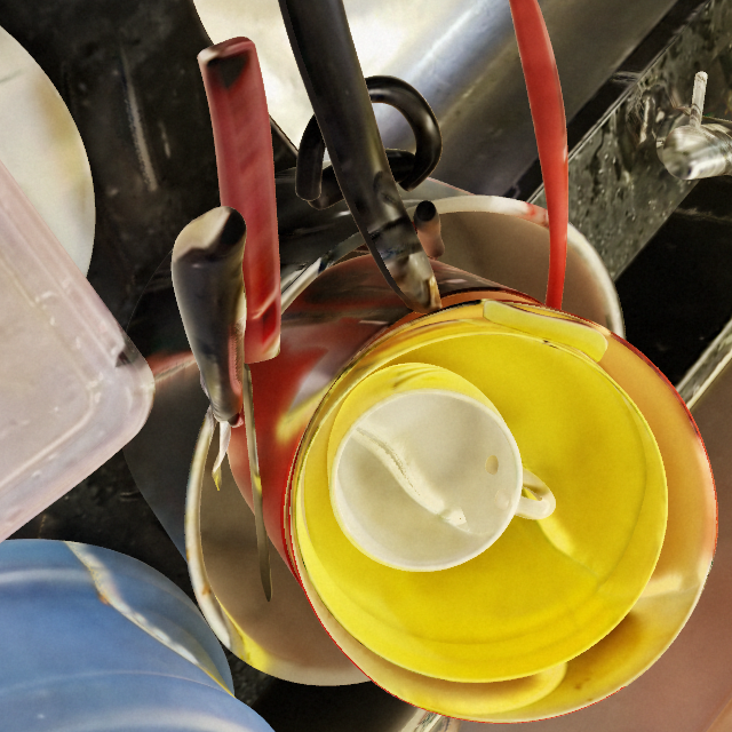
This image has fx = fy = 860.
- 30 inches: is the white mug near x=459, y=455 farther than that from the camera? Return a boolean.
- false
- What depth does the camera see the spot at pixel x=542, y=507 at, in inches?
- roughly 15.2 inches
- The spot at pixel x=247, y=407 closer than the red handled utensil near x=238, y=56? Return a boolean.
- false
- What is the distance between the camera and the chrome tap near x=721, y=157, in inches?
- roughly 21.5 inches
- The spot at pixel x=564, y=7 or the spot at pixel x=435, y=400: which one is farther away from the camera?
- the spot at pixel x=564, y=7
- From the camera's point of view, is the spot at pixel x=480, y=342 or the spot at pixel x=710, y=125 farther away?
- the spot at pixel x=710, y=125
